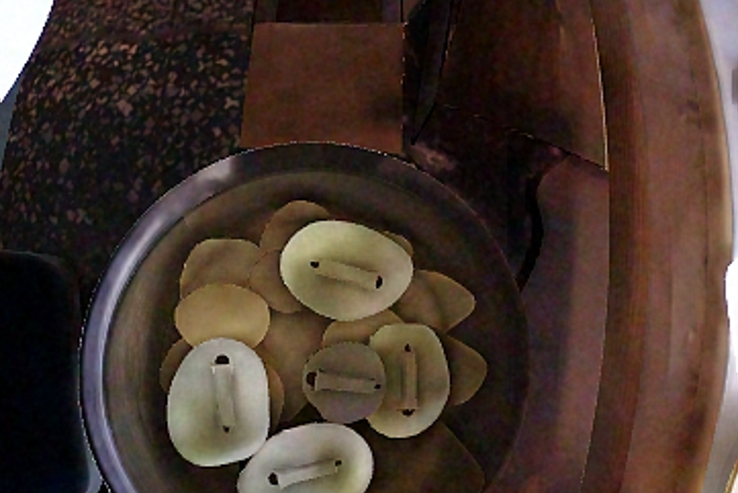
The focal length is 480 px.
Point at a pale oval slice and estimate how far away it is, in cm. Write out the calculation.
Location: (223, 404)
Opposite edges: (167, 401), (267, 401)
Size in the image = 267 - 167 = 100 px
True size ≈ 6.4 cm
Distance = focal length · true size / size in the image = 480 · 6.4 / 100 = 30.7 cm
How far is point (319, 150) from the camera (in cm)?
26.2
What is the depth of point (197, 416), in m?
0.29
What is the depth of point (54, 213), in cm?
58.0
